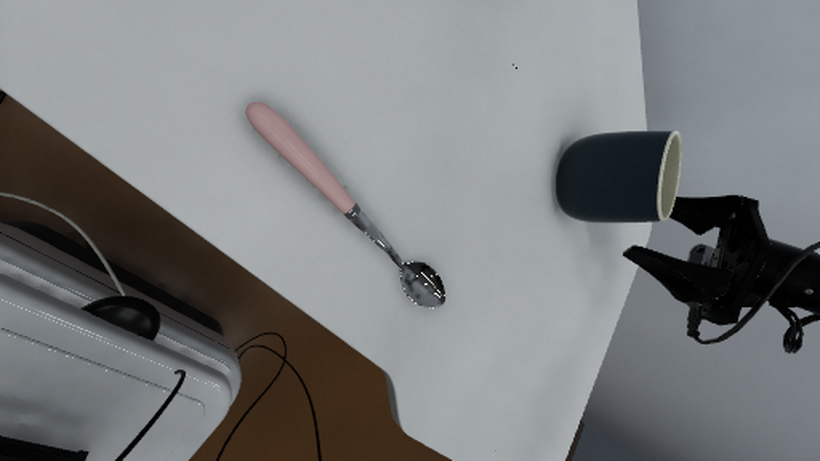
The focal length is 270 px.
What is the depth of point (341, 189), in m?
0.133
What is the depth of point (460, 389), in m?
0.229
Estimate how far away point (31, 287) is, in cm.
35.2
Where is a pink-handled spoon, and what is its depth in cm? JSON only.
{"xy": [271, 128], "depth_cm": 11.0}
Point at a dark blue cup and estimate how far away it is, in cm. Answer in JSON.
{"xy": [643, 192], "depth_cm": 22.8}
